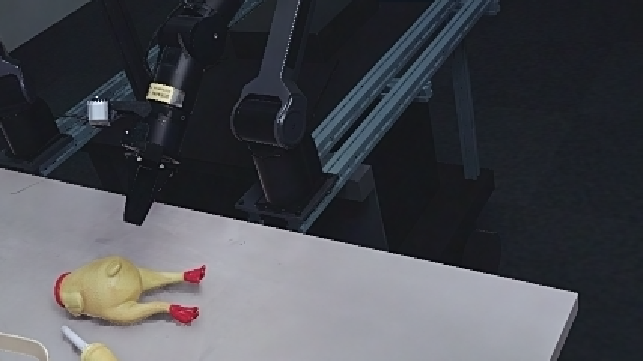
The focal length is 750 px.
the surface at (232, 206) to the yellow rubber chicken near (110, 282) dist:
0.52 m.
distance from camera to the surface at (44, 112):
1.41 m.
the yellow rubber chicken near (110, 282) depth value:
0.98 m.
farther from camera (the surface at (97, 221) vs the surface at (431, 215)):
The surface at (431, 215).
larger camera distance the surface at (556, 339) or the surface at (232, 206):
The surface at (232, 206).
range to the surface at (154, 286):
1.03 m.
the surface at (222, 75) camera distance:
1.60 m.
